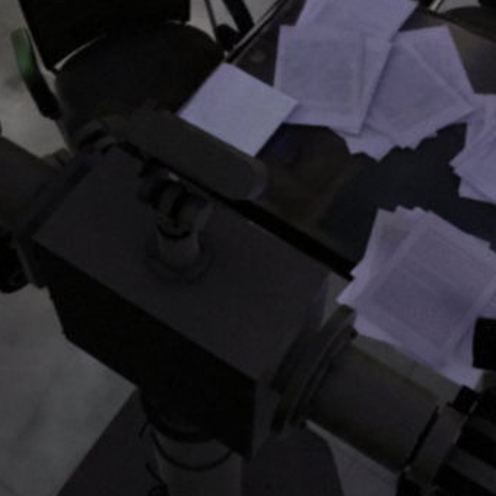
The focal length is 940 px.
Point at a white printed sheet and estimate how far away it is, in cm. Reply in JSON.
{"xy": [432, 261], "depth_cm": 197.2}
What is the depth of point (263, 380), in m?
1.04
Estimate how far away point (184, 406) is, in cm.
124.2
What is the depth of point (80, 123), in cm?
253.6
